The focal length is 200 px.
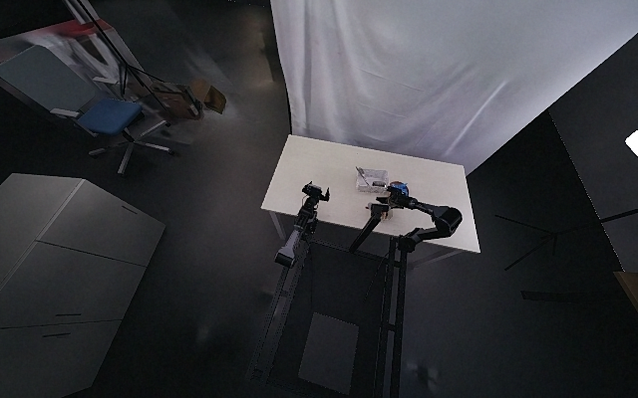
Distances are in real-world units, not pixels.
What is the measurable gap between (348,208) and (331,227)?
0.764 metres

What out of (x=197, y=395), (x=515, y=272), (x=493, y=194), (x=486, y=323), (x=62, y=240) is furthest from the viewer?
(x=493, y=194)

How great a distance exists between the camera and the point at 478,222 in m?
2.156

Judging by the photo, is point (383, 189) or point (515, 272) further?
point (515, 272)

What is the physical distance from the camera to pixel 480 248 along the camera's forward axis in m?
2.016

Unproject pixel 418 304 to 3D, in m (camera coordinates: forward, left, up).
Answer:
(1.741, -0.877, -0.938)

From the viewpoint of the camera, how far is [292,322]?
1021 millimetres

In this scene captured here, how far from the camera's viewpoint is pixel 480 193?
2340mm

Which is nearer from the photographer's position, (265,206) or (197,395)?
(265,206)

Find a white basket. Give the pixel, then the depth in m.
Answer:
[359,178], 1.446 m

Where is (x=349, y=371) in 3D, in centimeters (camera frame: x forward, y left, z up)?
(88.3, -13.6, -77.6)

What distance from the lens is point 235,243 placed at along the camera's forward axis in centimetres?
192.9

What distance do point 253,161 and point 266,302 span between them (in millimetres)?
1574

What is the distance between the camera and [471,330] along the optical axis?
5.461 ft

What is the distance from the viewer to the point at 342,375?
0.876 meters

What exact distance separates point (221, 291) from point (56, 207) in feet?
3.828

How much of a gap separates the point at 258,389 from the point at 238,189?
5.747 feet

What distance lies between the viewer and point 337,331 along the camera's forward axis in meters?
0.953
